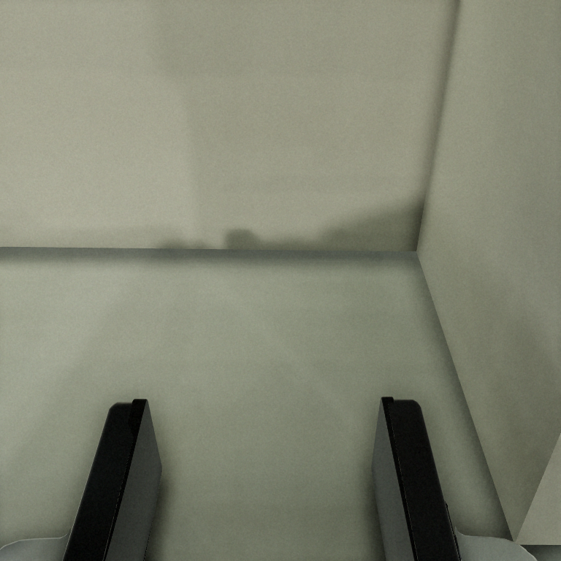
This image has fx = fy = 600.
- Tell me the distance from the camera to pixel (x=44, y=20). [millimeters] Digits only.
= 148
- How far off is pixel (x=44, y=20) from pixel (x=399, y=305), in millimeters? Digits only.
= 118
- i need the depth for pixel (x=5, y=20)
[millimeters] Digits only.
= 148
- Of the two, pixel (x=469, y=253) and pixel (x=440, y=162), which is closest to the camera?
= pixel (x=469, y=253)
- Is the gap between the camera and pixel (x=500, y=166) smaller than 60 mm? True or false?
= false
- Roughly how far is pixel (x=469, y=253) from pixel (x=105, y=102) in the actual scene, in millimeters? Digits only.
= 101
- Quick one: depth of pixel (x=105, y=102), in millimeters? Digits only.
= 160
